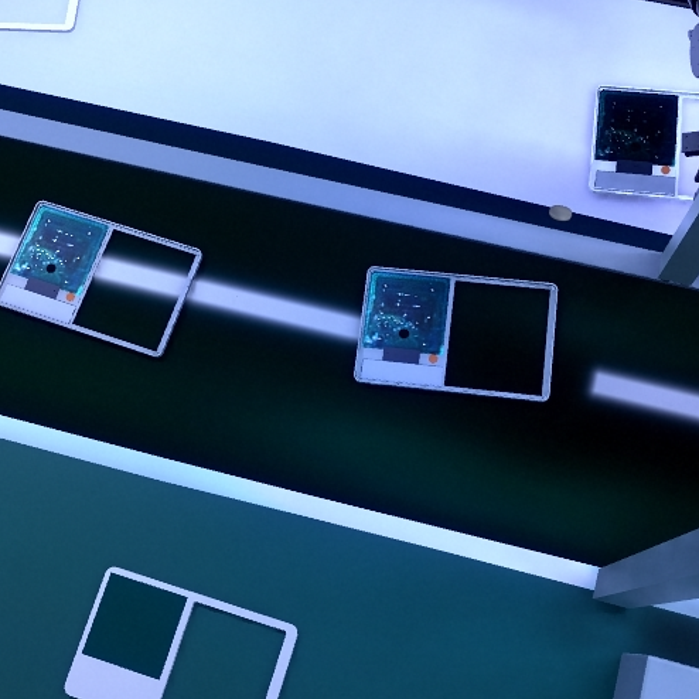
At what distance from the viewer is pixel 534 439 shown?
4.513 feet

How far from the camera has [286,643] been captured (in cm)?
131.1

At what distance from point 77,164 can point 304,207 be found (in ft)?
1.173

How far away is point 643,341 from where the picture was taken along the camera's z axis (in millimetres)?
1401

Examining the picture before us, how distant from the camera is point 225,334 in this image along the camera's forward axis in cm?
145.0

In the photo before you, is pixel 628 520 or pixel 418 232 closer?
pixel 628 520

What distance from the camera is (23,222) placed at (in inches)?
59.92

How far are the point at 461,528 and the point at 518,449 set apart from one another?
13.2cm

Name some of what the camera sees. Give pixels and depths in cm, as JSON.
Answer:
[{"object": "dark conveyor belt", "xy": [507, 481], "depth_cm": 136.3}]

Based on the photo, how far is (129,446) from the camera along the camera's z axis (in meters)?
1.416

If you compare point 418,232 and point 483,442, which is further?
point 418,232

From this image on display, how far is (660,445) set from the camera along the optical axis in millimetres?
1360

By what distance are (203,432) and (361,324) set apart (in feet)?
0.875

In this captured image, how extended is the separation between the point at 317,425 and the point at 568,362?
1.168 feet

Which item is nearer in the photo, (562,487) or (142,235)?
(562,487)

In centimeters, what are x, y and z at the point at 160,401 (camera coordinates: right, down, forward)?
(-26.6, 7.3, 143.0)

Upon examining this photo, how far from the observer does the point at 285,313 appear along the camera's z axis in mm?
1452

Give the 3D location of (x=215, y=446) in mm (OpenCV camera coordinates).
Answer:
(-185, 134, 1406)
